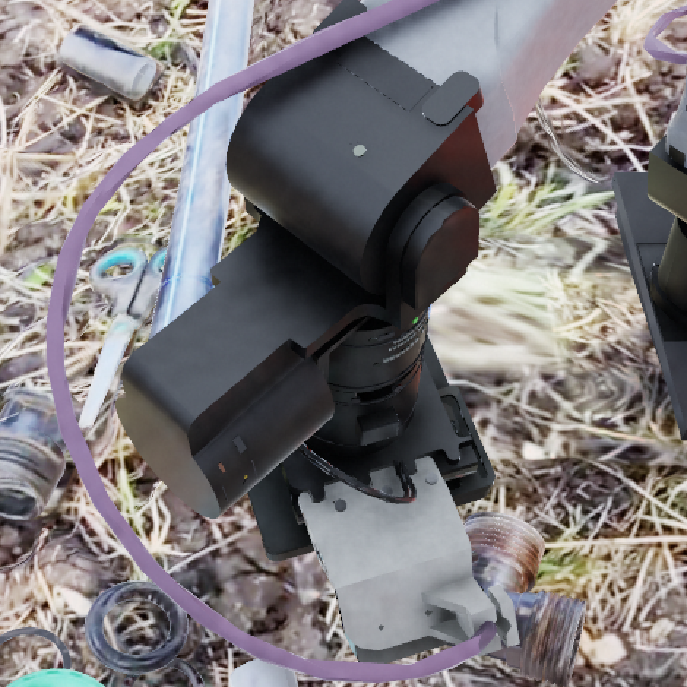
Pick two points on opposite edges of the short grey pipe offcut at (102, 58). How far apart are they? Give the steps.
Real size ≈ 6.9 cm
Edge pixels: (64, 38), (151, 84)
Size in the image = √((151 - 64)² + (84 - 38)²) = 98 px
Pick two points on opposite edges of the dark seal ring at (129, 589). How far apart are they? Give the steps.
Real size ≈ 5.2 cm
Edge pixels: (99, 596), (170, 662)
Size in the image = √((170 - 99)² + (662 - 596)²) = 97 px
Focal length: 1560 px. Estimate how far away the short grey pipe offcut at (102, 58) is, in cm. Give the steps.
Distance = focal length · real size / size in the image = 1560 · 6.9 / 98 = 109.8 cm
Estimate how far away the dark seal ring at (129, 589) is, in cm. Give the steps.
Distance = focal length · real size / size in the image = 1560 · 5.2 / 97 = 83.6 cm
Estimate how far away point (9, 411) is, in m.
0.86
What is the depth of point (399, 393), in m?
0.62
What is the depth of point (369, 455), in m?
0.66
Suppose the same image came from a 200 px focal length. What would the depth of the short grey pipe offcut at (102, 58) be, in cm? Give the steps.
Distance = focal length · real size / size in the image = 200 · 6.9 / 98 = 14.1 cm
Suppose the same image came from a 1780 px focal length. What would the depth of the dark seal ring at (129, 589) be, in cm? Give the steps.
Distance = focal length · real size / size in the image = 1780 · 5.2 / 97 = 95.4 cm
